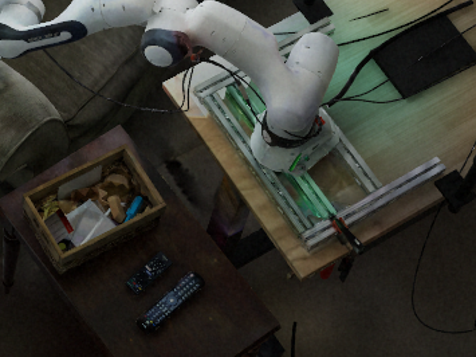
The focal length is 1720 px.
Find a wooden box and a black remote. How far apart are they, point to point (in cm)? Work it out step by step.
Wooden box: pixel (106, 242), depth ≈ 423.8 cm
Black remote: pixel (153, 269), depth ≈ 427.2 cm
Offset across the image ≈ 13.7 cm
Depth offset = 427.2 − 423.8 = 3.4 cm
Total distance = √(offset across the image² + depth offset²) = √(13.7² + 3.4²) = 14.1 cm
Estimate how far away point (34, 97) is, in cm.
441.8
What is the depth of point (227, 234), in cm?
450.1
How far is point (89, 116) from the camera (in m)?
4.698
